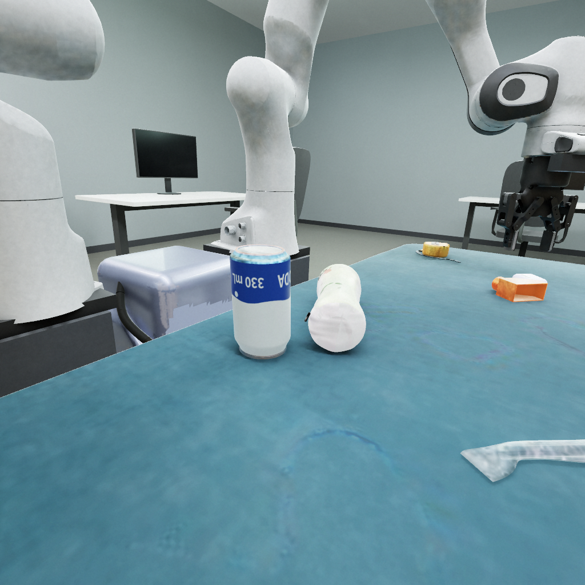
**Please tell me the depth of the spot at <173, 393> as seen from the camera. In inches, please. Tell me briefly.**
It's about 12.7 in away.

**How far off is the spot at <275, 273> from the white bottle at <341, 332> (inches)? Tell me briefly.**
Roughly 3.9 in.

**the depth at the blue white can at <272, 286> (inches)? Tell me briefly.**
It's 14.1 in away.

